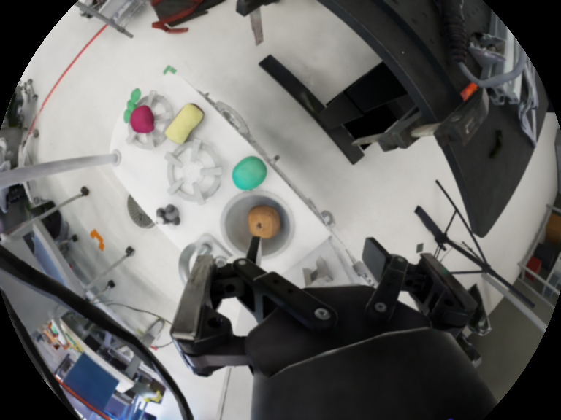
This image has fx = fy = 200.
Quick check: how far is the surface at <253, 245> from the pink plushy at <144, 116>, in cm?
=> 37.2
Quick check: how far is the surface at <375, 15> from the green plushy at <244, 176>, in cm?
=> 30.5
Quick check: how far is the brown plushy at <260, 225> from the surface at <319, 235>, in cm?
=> 13.3
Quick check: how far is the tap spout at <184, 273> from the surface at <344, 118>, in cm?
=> 55.4
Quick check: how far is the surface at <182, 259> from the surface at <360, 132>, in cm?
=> 78.6
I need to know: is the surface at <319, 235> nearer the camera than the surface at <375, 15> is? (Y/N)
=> N
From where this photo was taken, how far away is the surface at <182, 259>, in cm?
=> 30.1
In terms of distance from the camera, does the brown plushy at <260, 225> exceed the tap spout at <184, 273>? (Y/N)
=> Y
